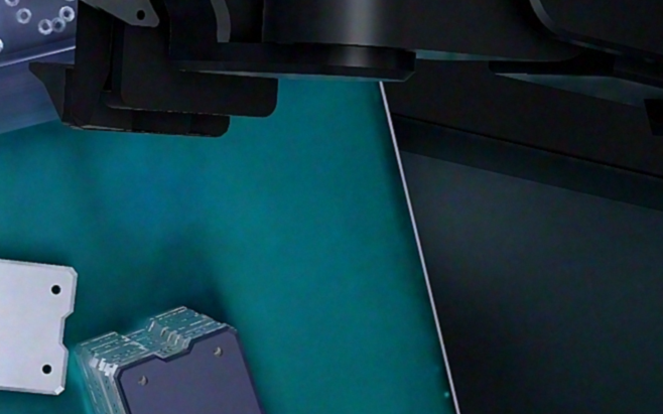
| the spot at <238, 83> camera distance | 0.821 meters |
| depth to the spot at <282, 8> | 0.730 meters |
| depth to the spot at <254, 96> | 0.826 meters |
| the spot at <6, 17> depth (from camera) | 0.972 meters |
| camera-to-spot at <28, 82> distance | 0.966 meters |
